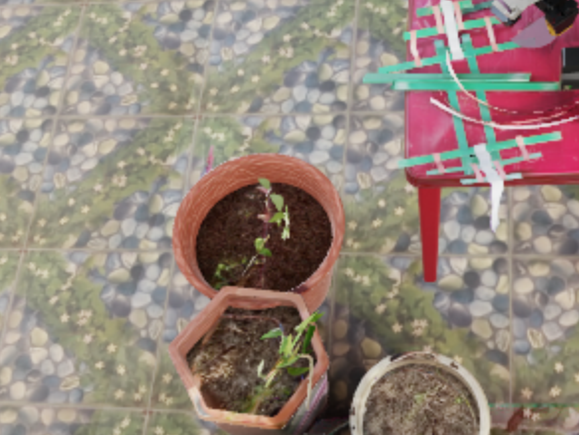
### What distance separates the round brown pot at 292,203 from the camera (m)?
Roughly 1.99 m.

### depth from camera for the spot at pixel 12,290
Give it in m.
Roughly 2.24 m.

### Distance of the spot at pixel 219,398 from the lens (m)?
Roughly 1.75 m.

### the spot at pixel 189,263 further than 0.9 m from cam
Yep.

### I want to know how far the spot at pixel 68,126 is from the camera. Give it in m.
Roughly 2.46 m.

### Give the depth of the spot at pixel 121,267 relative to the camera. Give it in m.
Roughly 2.22 m.

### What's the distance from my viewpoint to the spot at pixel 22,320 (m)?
Roughly 2.19 m.

